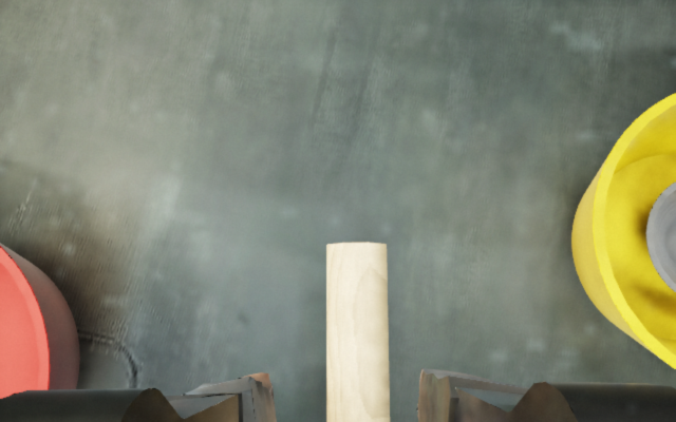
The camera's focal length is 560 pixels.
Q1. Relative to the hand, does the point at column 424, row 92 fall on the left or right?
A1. For the point at column 424, row 92, it's right.

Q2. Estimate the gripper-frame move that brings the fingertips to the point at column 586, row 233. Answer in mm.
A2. Shift 79 mm right, 40 mm up and 41 mm forward.

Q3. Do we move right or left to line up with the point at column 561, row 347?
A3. Confirmed: right.

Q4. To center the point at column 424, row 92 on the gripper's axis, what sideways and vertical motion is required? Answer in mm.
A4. To center the point at column 424, row 92 on the tool axis, the gripper moves 33 mm right and 96 mm up.

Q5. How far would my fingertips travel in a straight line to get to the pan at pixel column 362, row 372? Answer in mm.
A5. 10 mm.

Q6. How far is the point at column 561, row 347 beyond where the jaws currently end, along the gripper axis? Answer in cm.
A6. I'd say 7.0 cm.

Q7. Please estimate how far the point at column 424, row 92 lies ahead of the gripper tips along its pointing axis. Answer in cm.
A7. The point at column 424, row 92 is 8.6 cm ahead.

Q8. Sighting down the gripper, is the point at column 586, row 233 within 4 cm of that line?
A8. No.

